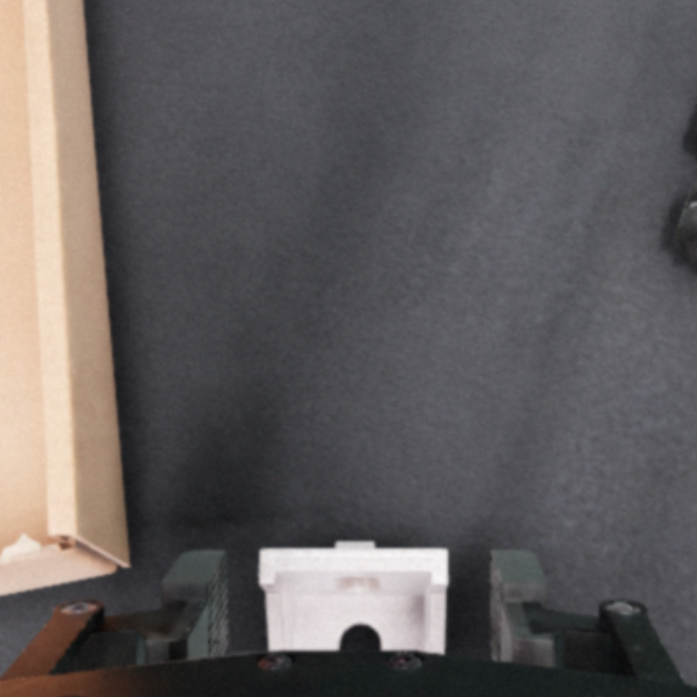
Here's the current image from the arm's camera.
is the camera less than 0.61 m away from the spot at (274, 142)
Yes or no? yes
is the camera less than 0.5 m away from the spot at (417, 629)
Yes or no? yes
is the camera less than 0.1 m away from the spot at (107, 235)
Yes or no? no
